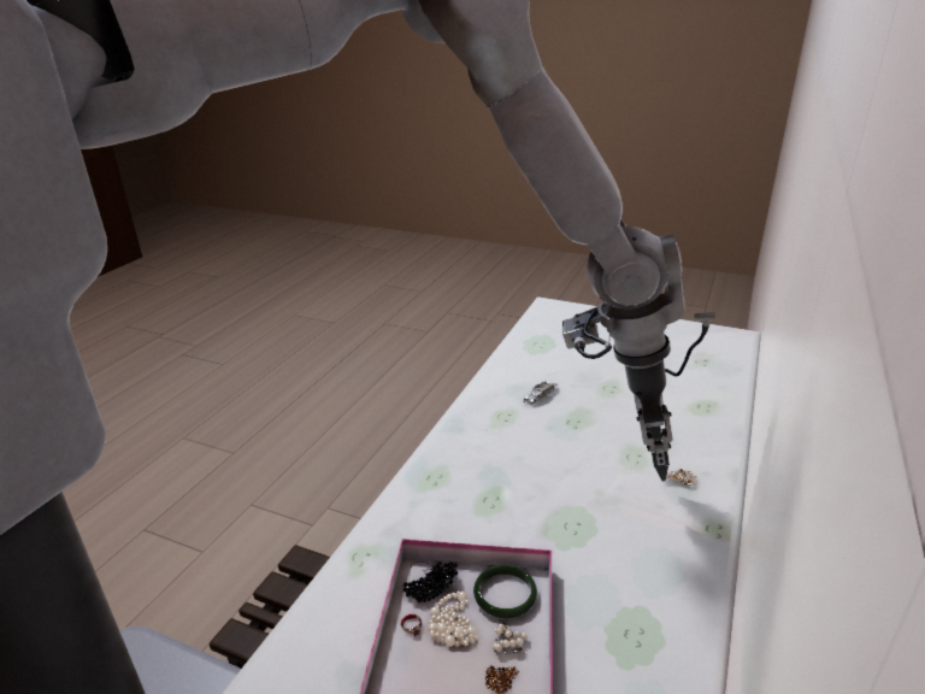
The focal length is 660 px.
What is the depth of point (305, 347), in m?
2.44
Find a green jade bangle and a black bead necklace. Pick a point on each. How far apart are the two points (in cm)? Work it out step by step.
Green jade bangle: pixel (496, 611), depth ≈ 76.3 cm
Black bead necklace: pixel (445, 577), depth ≈ 80.9 cm
Offset across the image ≈ 6.5 cm
Depth offset = 80.9 − 76.3 = 4.6 cm
Total distance = √(offset across the image² + depth offset²) = √(6.5² + 4.6²) = 8.0 cm
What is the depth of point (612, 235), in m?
0.72
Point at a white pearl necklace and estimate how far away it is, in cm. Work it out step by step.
Pixel: (443, 633)
Edges: (427, 626), (466, 616)
Size in pixels = √((466 − 427)² + (626 − 616)²) = 40 px
Real size ≈ 4.7 cm
Distance = focal length × real size / size in pixels = 660 × 4.7 / 40 = 77.5 cm
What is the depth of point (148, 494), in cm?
175.0
